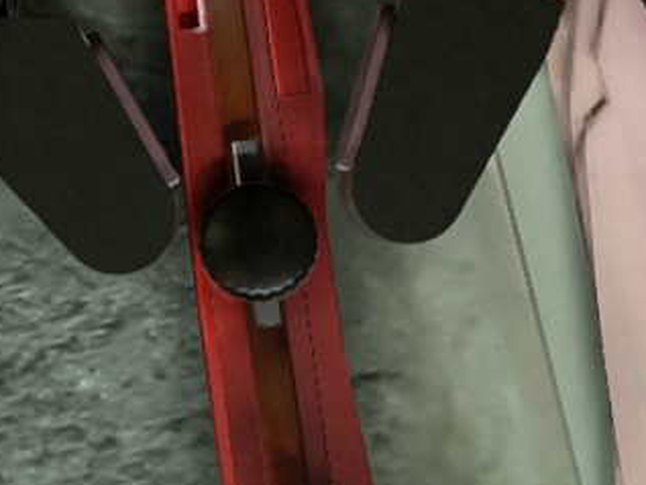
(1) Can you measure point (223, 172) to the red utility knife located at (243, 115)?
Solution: 1.3cm
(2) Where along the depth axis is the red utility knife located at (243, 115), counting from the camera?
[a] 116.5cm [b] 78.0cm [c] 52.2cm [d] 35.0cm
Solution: [d]
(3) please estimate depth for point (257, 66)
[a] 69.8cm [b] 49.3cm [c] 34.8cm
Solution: [c]
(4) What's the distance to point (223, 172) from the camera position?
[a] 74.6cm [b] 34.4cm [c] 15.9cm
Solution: [b]
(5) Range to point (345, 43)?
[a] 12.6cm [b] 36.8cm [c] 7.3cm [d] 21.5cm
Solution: [b]
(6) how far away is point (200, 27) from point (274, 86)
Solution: 1.9cm
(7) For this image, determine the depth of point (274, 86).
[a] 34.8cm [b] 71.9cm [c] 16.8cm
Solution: [a]
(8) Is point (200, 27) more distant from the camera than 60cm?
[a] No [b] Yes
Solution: [a]
